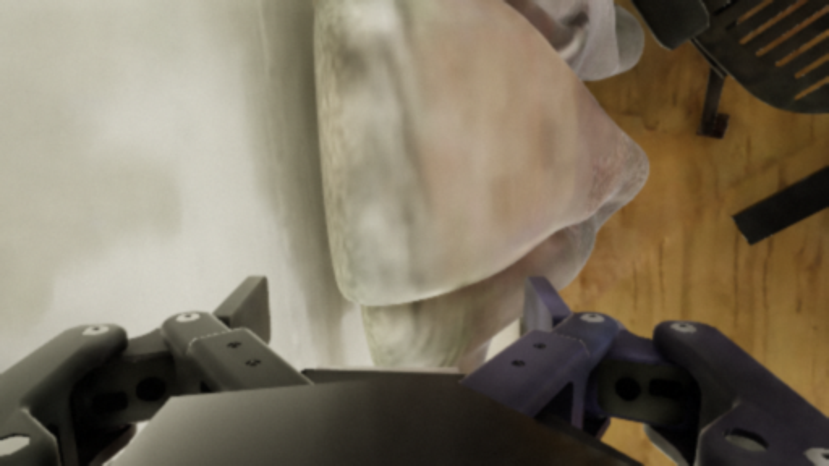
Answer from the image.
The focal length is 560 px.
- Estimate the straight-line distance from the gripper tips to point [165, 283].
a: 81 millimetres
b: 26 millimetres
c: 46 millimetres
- a
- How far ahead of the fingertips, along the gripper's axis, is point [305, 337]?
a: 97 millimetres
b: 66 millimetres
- a
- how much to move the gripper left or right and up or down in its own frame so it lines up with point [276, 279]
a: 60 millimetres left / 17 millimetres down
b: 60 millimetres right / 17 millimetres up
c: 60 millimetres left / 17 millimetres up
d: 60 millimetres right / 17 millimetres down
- a
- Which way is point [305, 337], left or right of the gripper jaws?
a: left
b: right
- a
